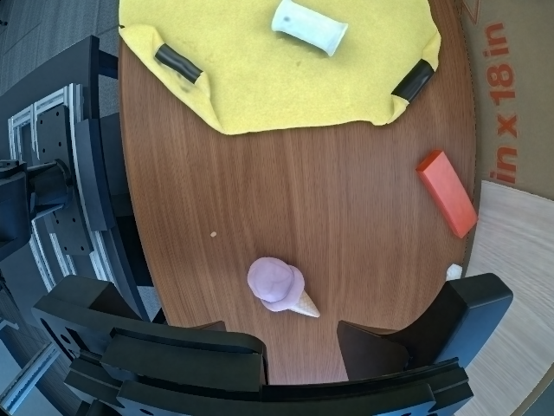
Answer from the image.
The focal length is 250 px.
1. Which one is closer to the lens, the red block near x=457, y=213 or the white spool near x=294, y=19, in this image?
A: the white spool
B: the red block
A
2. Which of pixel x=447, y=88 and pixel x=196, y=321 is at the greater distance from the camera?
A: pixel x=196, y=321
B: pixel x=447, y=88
A
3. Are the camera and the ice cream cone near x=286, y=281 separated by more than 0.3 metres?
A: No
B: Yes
A
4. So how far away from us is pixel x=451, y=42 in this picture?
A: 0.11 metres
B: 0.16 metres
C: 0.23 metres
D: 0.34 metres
B
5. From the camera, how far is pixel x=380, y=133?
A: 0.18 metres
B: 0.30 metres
A
